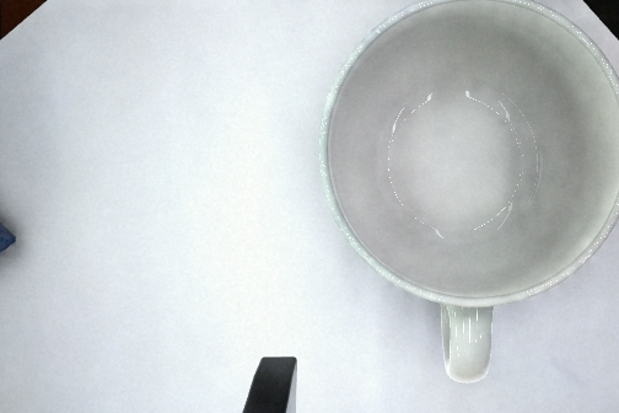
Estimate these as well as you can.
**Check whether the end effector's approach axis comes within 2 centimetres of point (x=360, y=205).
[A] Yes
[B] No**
B

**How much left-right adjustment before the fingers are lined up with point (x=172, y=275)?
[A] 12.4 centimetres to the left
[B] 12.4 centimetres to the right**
A

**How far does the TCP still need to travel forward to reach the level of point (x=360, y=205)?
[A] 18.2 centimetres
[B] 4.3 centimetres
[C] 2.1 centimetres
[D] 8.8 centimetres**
A

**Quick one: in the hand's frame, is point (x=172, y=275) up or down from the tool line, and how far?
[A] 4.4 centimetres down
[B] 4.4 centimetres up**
A

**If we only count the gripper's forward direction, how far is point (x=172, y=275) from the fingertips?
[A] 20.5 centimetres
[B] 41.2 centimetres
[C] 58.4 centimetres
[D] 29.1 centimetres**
A

